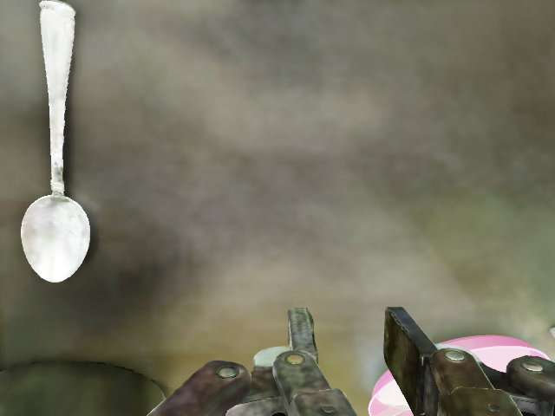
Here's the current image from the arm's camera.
- vertical distance from gripper axis to pixel [491, 55] (end-effector frame)?
- Moving 113 mm up aligns it.
- vertical distance from gripper axis to the silver metal spoon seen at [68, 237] (end-effector frame)?
- Moving 14 mm up aligns it.
- vertical distance from gripper axis to pixel [484, 191] (end-effector frame)?
- Moving 37 mm up aligns it.
- left/right distance from the fingertips to the silver metal spoon
- Estimate: 146 mm to the left.
- How much further along its pointing direction must the tool tip go to reach the level of the silver metal spoon?
- 101 mm in the pointing direction.
- Does pixel [491, 55] lie on the left-hand or right-hand side of the gripper?
- Easy: right.
